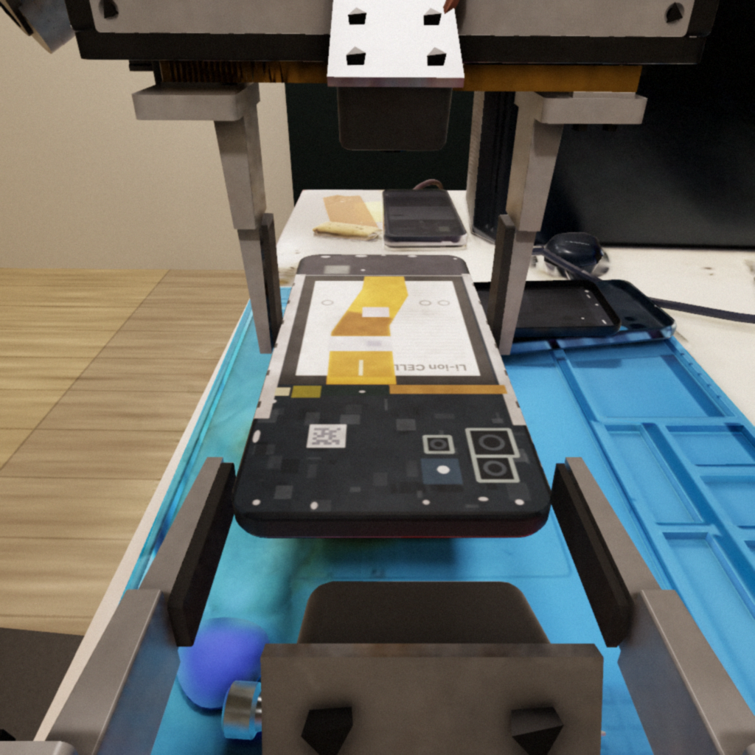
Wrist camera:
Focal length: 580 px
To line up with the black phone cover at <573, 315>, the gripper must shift right.
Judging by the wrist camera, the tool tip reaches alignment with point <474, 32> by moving up.
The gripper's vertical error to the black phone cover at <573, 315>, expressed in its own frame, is 6.1 centimetres down.
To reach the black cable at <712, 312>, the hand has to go right.
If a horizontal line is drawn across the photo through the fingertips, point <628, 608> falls below it.
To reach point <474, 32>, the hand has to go right.
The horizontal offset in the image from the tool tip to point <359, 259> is 1.2 centimetres to the left.
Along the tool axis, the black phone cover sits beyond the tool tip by 25.5 centimetres.
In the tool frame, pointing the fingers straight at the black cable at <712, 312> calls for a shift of 24.4 centimetres to the right and 6.9 centimetres down.
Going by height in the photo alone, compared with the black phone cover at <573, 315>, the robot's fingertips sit lower.
